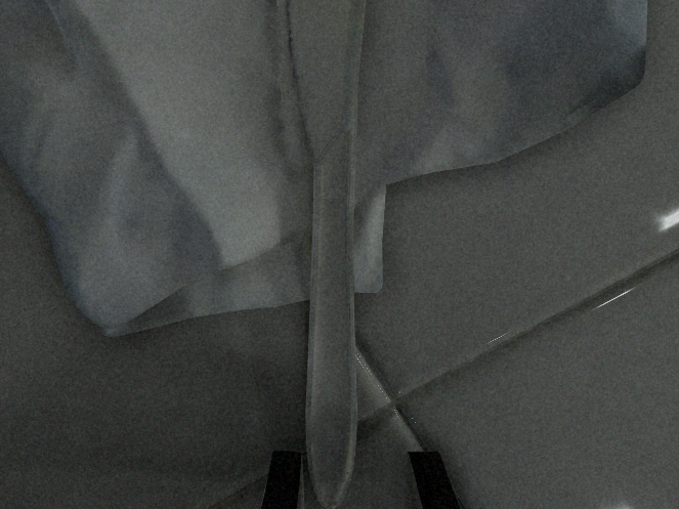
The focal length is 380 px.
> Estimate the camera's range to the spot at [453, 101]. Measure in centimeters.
Roughly 7.5 cm.
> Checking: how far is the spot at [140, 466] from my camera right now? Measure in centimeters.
Roughly 10.2 cm.
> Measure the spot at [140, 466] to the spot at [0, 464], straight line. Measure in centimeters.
Roughly 3.6 cm.
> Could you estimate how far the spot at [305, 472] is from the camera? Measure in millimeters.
Roughly 104 mm.
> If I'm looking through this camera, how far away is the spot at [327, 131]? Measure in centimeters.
Roughly 7.5 cm.
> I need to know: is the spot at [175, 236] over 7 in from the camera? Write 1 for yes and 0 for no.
0
